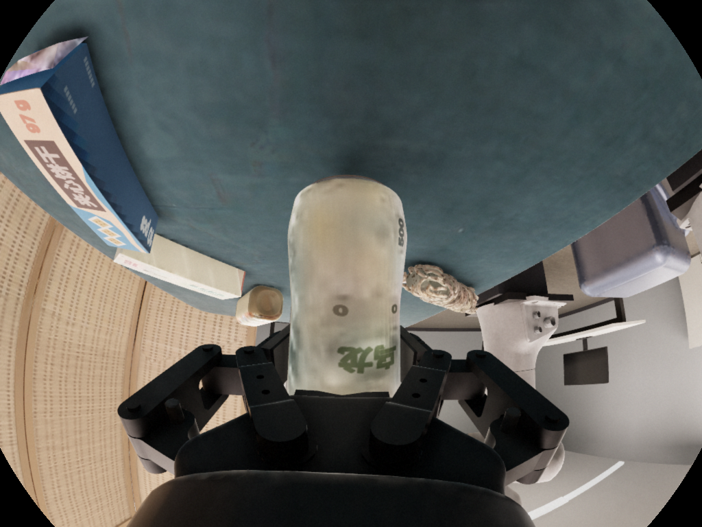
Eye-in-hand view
- Find the depth of the surface at (233, 92).
- 11.5 cm
- From where this photo was taken, how far away is the surface at (195, 131)?
- 13.9 cm
- How far away from the viewer does the white toothpaste box near (184, 259) sit?
- 30.6 cm
